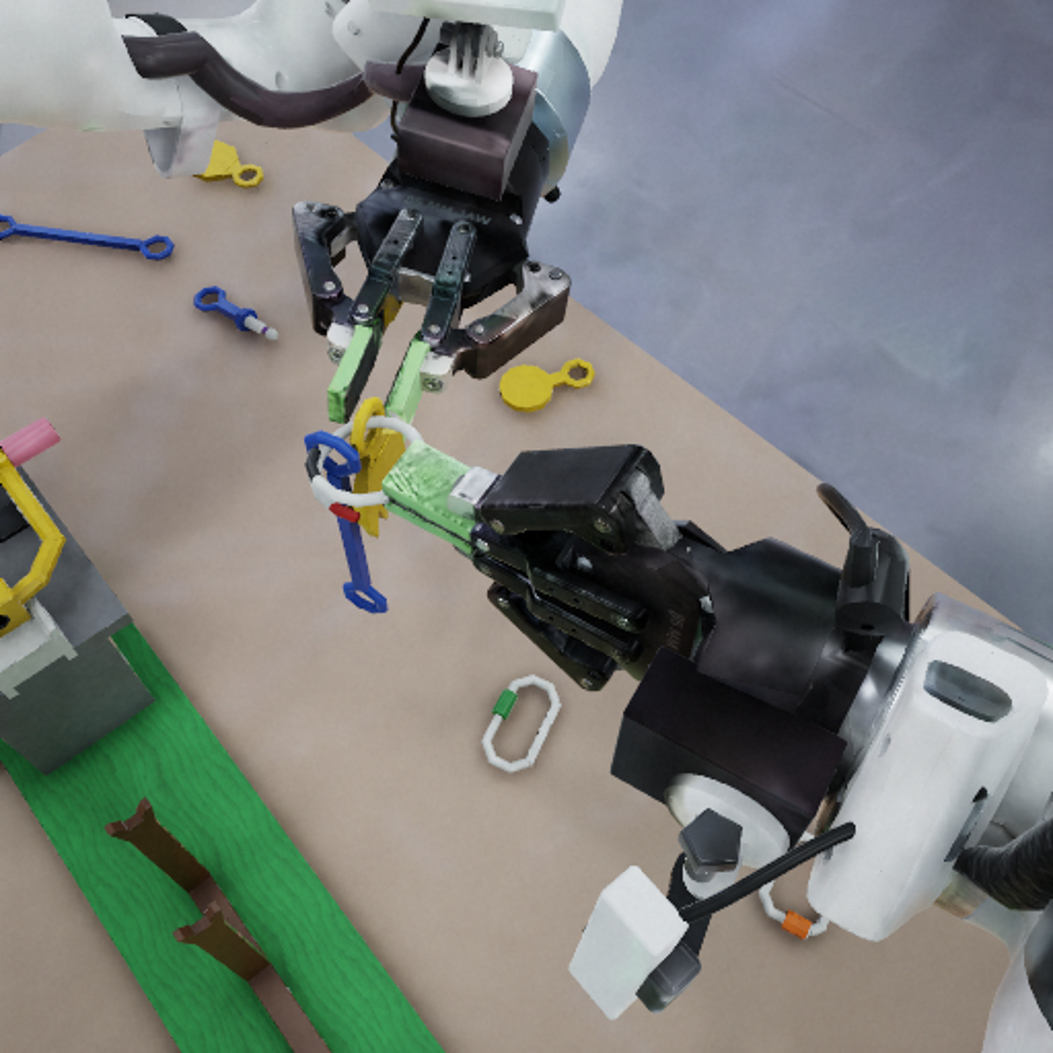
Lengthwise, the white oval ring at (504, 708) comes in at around 6 cm.
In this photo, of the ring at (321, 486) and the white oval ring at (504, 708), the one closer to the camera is the ring.
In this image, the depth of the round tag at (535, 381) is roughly 77 cm.
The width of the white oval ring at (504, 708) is 3 cm.
